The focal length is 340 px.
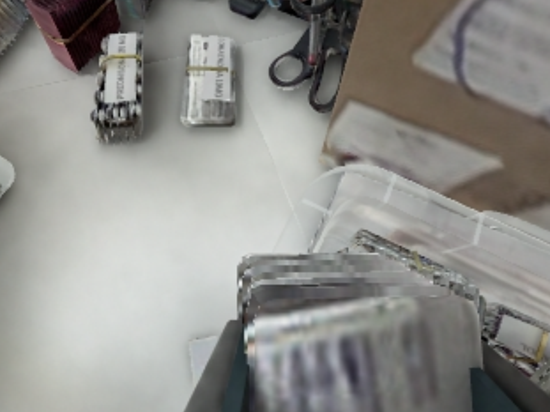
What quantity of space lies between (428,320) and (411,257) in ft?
0.491

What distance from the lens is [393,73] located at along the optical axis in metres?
0.155

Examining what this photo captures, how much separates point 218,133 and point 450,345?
264 mm

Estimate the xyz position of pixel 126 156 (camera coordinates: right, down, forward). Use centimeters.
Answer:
(-12.7, -4.7, 29.2)

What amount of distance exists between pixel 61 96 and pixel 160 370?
25.0cm

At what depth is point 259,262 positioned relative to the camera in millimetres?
86

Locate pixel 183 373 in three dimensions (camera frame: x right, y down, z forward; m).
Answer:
(-0.063, 0.113, 0.254)

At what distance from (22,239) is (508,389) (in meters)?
0.320

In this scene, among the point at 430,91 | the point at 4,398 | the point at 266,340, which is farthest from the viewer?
the point at 4,398

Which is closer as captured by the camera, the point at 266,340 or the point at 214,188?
the point at 266,340

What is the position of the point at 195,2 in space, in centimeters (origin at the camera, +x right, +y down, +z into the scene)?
(-8.3, -21.8, 33.3)

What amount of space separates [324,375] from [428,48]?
133 millimetres

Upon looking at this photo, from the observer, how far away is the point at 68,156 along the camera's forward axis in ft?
0.957

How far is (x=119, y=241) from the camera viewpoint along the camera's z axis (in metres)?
0.275

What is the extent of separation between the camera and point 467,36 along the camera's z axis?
12.1 cm

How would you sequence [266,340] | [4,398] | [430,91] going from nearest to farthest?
[266,340] → [430,91] → [4,398]

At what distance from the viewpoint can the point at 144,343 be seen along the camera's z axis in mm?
259

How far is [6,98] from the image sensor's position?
12.00 inches

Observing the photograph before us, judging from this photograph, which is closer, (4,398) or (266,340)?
(266,340)

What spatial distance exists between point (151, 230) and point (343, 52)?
227 millimetres

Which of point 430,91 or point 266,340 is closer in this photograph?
point 266,340

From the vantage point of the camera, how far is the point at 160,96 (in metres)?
0.306

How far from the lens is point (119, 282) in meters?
0.268
